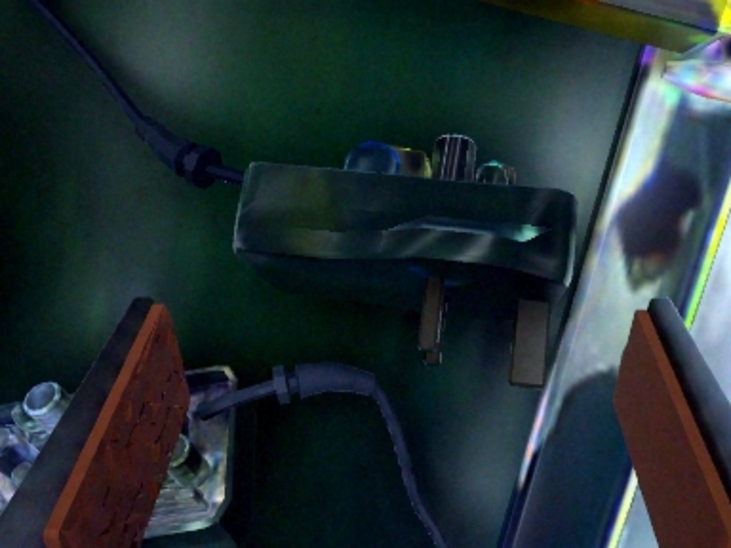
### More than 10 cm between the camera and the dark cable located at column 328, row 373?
yes

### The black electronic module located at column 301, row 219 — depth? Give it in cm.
14.6

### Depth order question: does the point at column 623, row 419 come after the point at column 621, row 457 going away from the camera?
no

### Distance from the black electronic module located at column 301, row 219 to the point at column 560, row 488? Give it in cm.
10.5

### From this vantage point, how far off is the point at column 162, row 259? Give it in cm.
20.3

